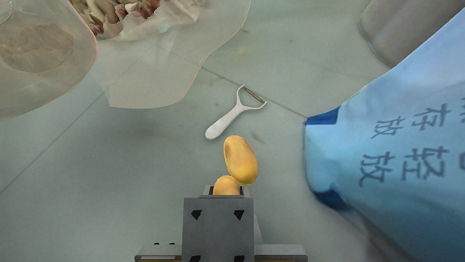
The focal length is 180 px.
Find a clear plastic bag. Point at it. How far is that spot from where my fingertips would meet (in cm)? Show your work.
Where the fingertips would meet: at (226, 191), depth ≈ 17.4 cm
Clear plastic bag: at (128, 76), depth ≈ 33.8 cm
Ahead = object depth - fingertip depth = 33.8 - 17.4 = 16.4 cm
Right of the fingertips ≈ -18.5 cm
Down from the fingertips ≈ -15.6 cm
Straight-line distance = √(ahead² + right² + down²) = √(16.4² + (-18.5)² + (-15.6)²) = 29.2 cm
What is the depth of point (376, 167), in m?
0.176
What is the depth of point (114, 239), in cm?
24.5
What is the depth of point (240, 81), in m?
0.347
